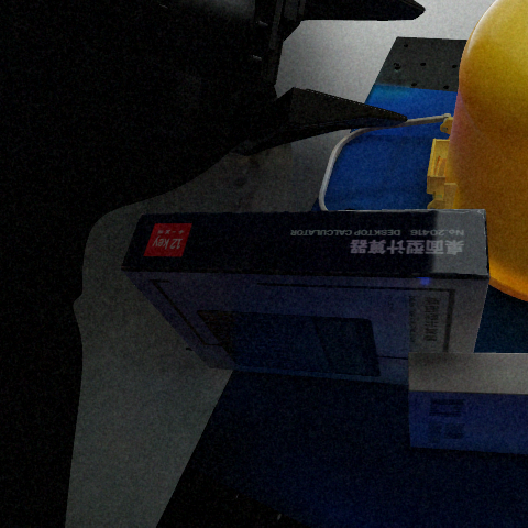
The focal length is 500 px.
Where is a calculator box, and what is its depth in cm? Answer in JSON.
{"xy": [207, 290], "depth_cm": 25.9}
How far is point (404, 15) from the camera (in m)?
0.321
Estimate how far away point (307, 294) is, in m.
0.243
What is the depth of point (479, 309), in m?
0.227
